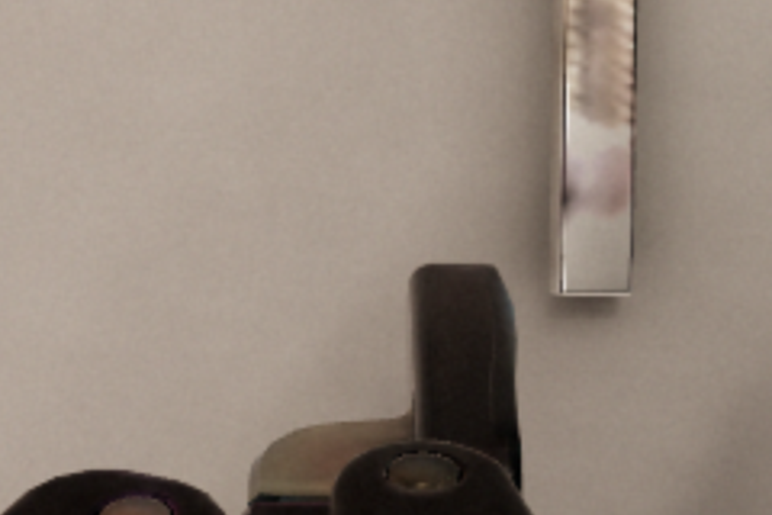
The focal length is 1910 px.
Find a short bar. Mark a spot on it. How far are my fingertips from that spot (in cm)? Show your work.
Where the fingertips would meet: pixel (686, 368), depth ≈ 17.1 cm
Short bar: pixel (590, 172), depth ≈ 23.6 cm
Forward = object depth - fingertip depth = 23.6 - 17.1 = 6.5 cm
Right of the fingertips ≈ -0.2 cm
Down from the fingertips ≈ -2.2 cm
Total distance = √(forward² + right² + down²) = √(6.5² + (-0.2)² + (-2.2)²) = 6.9 cm
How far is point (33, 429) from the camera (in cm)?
24.6
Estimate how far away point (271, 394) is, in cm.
24.7
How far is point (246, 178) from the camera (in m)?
0.246
